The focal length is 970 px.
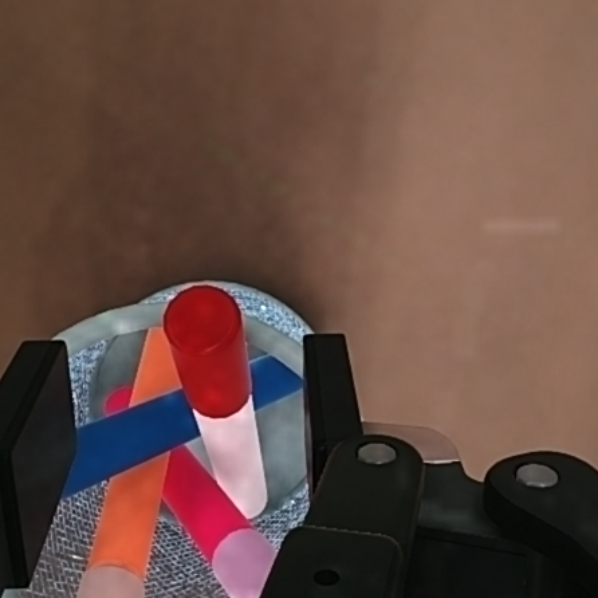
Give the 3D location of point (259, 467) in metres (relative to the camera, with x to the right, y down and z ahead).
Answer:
(-0.011, 0.047, 0.270)

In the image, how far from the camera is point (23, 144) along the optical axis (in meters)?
0.30

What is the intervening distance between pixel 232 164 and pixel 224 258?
0.03m

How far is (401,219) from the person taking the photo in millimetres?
307

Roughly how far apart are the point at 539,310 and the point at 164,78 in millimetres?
140

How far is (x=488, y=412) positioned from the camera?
31.5 cm

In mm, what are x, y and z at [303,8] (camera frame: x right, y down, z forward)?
(1, -90, 300)

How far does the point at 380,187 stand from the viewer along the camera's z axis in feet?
1.00

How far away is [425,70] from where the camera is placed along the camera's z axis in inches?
11.90

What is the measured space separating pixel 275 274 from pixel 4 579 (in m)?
0.19

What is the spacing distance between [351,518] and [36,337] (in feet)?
0.73

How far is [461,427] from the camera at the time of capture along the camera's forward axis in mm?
315

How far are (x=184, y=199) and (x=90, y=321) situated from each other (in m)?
0.11

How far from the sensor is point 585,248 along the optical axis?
309 mm

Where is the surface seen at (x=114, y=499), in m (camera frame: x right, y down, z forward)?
(-0.045, 0.049, 0.238)

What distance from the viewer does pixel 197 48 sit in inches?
11.85

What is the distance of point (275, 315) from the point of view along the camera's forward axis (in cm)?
26.9

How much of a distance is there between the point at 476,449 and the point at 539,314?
48mm
